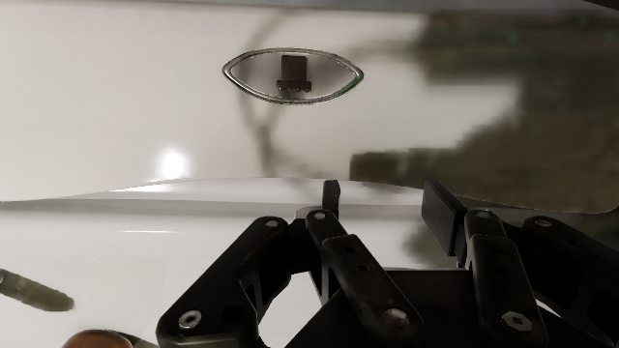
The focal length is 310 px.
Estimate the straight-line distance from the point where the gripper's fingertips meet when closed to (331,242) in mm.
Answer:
78

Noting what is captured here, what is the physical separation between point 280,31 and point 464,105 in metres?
0.14

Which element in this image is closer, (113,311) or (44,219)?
(44,219)

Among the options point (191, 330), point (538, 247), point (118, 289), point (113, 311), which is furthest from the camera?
point (113, 311)

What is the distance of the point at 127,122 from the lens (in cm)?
21.2

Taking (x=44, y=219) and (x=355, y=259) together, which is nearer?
(x=355, y=259)

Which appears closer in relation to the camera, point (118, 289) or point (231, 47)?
point (231, 47)

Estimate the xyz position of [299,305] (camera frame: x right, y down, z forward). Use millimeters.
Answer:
(-9, 123, 288)

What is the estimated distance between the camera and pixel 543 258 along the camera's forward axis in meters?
0.11

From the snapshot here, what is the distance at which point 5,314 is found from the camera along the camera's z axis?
11.34 inches

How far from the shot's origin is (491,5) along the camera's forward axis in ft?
0.85

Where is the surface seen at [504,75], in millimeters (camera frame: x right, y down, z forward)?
(135, -68, 215)

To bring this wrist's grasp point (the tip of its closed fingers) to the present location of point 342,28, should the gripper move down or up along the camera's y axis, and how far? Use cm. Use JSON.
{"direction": "up", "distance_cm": 10.9}

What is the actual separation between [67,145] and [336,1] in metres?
0.23

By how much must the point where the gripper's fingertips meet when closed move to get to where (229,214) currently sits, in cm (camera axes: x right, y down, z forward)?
(-9.8, 1.9, 6.6)

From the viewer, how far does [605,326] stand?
0.303 feet

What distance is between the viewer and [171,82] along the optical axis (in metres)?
0.21

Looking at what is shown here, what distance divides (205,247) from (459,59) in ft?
0.74

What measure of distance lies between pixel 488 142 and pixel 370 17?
4.76 inches

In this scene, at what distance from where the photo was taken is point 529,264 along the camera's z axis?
11.0 cm

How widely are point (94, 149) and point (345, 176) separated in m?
0.18

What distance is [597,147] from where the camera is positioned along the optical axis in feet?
0.74

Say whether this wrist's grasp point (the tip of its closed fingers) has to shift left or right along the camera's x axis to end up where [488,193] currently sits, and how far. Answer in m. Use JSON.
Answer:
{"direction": "right", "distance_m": 0.094}

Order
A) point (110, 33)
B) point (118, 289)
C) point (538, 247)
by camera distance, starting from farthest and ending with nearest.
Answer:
point (118, 289), point (110, 33), point (538, 247)

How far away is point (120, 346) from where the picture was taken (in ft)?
1.00

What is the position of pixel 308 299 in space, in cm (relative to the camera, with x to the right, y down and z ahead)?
(-0.1, 11.3, 28.1)

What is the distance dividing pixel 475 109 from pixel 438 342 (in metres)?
0.19
